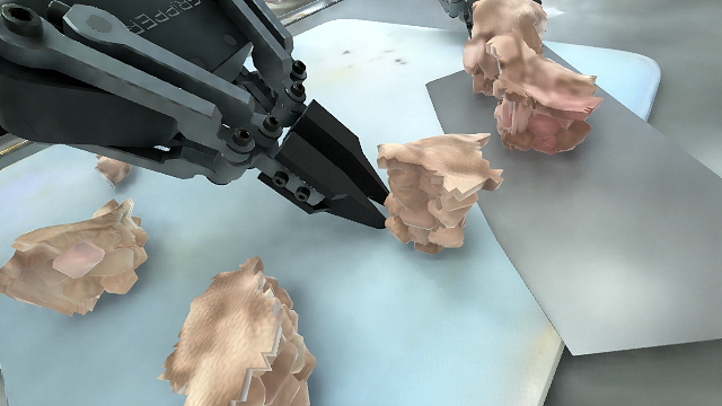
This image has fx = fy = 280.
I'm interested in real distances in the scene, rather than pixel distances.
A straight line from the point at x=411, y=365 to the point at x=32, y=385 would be 14.3 centimetres long.
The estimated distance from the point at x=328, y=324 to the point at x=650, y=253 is 12.3 centimetres.
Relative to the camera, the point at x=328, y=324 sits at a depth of 10.9 centimetres.
